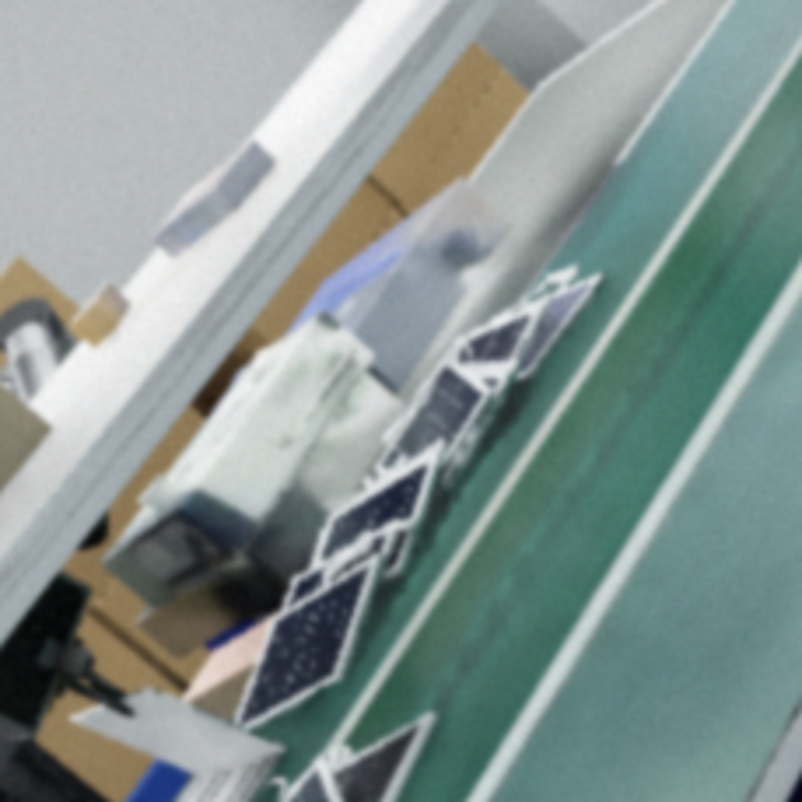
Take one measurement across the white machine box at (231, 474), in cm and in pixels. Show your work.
Actual size: about 42.8 cm
Edge pixels: (141, 598), (340, 326)
Apparent size = sqrt((340 - 141)^2 + (598 - 326)^2) = 337 px
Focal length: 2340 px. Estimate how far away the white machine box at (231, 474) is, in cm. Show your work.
Depth = focal length * actual size / apparent size = 2340 * 42.8 / 337 = 297.2 cm
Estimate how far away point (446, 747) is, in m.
1.986
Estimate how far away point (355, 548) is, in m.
2.532
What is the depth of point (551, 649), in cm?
195.6
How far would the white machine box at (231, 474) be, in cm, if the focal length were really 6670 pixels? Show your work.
Depth = focal length * actual size / apparent size = 6670 * 42.8 / 337 = 847.1 cm
